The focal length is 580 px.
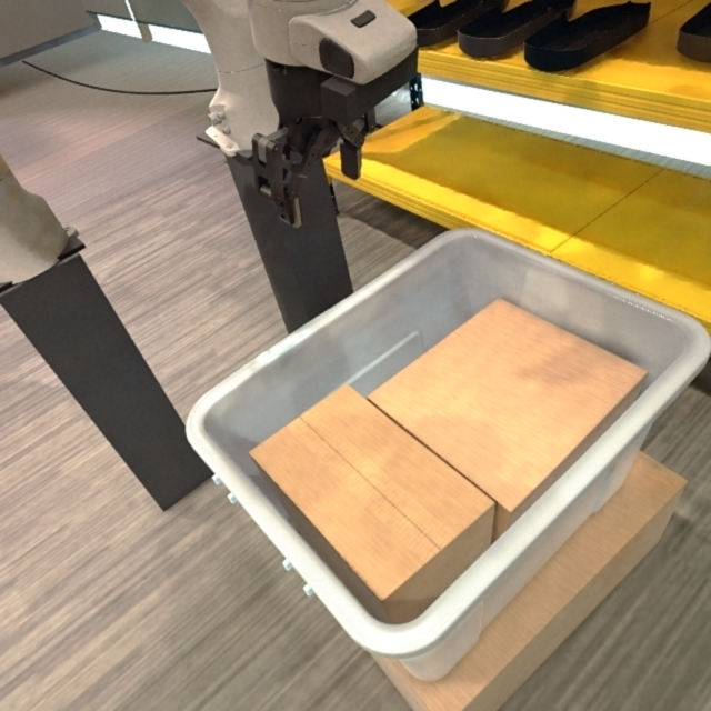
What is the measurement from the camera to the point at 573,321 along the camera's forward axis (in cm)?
88.2

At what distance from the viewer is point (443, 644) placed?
0.672m

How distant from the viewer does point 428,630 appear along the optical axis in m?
0.532

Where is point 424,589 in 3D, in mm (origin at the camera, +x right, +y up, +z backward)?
(82, -278, -683)

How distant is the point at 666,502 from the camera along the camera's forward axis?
2.959 ft

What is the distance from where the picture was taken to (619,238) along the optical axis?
1364 mm

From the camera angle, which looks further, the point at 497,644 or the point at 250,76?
the point at 250,76

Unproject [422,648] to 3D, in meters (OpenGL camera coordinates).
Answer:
(0.061, -0.267, -0.525)

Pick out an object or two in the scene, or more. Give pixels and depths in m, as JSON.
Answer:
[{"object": "plastic box", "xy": [440, 302], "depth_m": 1.015}]

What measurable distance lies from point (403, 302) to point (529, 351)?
21.7 cm

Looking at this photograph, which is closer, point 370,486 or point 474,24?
point 370,486

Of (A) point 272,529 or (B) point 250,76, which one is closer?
(A) point 272,529

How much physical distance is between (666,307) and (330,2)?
59.6 cm

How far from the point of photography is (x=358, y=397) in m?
0.830

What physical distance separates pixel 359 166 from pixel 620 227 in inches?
40.36

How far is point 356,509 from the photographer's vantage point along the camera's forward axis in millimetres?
702

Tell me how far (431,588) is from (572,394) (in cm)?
32.5

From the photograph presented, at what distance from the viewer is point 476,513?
671mm
